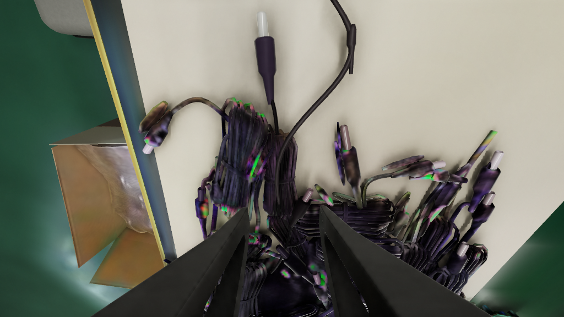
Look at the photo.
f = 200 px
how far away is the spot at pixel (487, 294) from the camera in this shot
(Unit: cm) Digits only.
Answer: 26.3
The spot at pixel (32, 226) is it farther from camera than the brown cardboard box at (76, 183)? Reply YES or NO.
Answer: YES
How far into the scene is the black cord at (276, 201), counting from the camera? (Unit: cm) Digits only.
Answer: 16.1
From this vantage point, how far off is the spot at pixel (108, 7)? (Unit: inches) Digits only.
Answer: 4.5
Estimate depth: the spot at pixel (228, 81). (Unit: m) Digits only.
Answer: 0.130
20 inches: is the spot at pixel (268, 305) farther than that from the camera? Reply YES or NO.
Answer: NO
